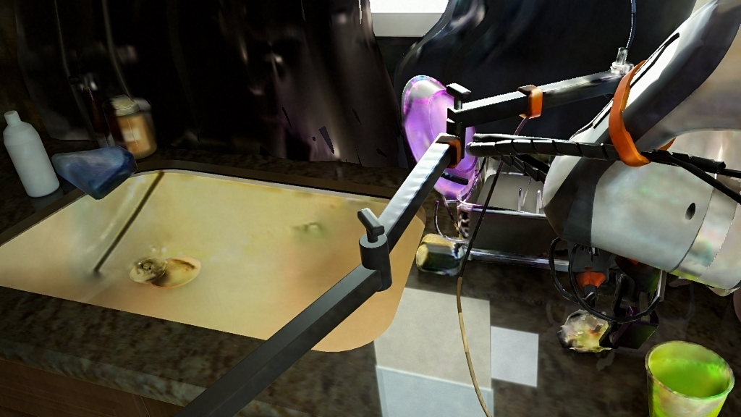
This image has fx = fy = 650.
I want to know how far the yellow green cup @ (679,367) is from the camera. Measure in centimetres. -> about 71 centimetres
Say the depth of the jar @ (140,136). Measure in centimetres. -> about 140 centimetres
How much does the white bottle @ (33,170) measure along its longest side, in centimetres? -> about 18 centimetres
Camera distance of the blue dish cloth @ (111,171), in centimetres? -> about 129 centimetres
